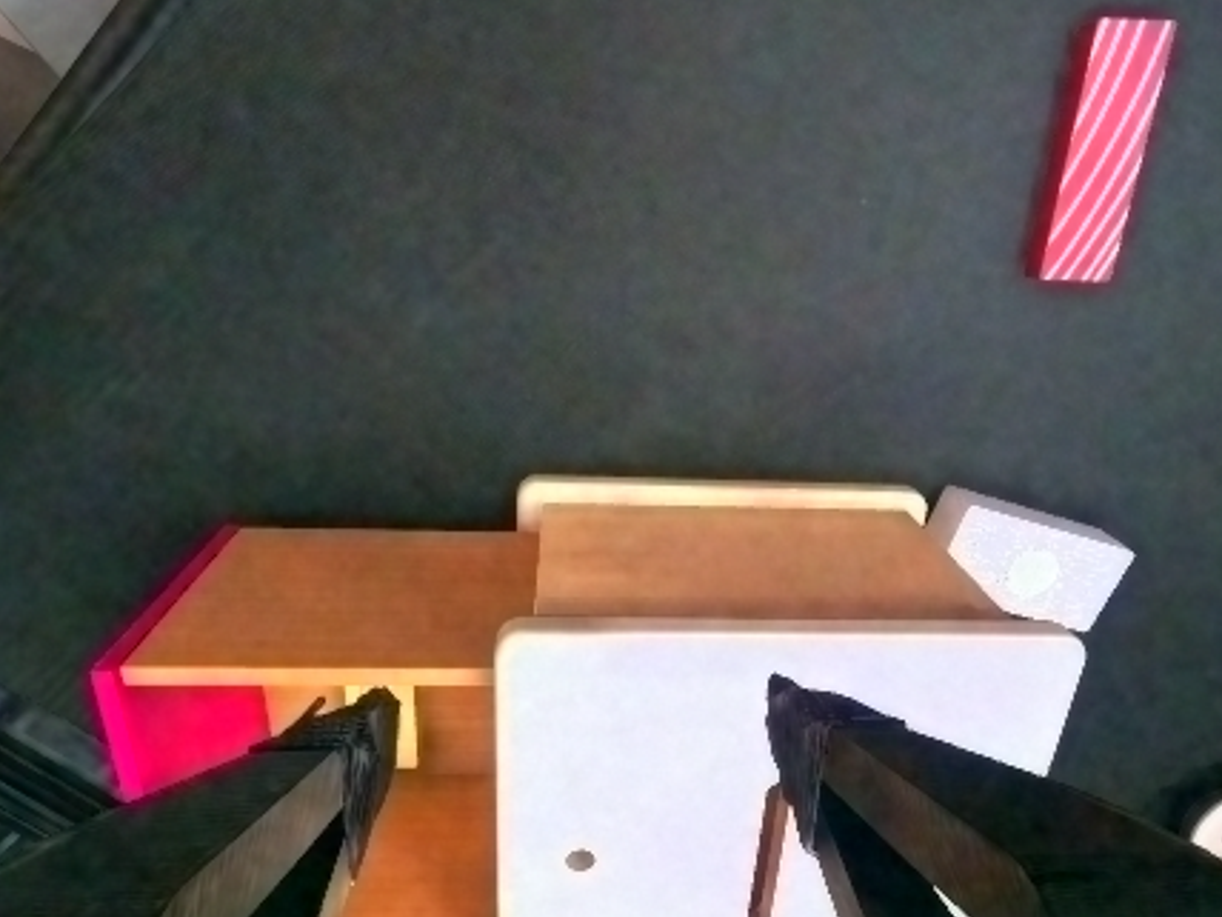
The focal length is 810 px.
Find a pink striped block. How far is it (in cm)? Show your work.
Location: (1120, 84)
Opposite edges: (1054, 139), (1142, 158)
Size in pixels = √((1142 − 1054)² + (158 − 139)²) = 90 px
True size ≈ 2.8 cm
Depth = focal length × true size / size in pixels = 810 × 2.8 / 90 = 25.2 cm
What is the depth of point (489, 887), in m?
0.277
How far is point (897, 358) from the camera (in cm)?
28.5
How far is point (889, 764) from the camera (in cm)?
10.1
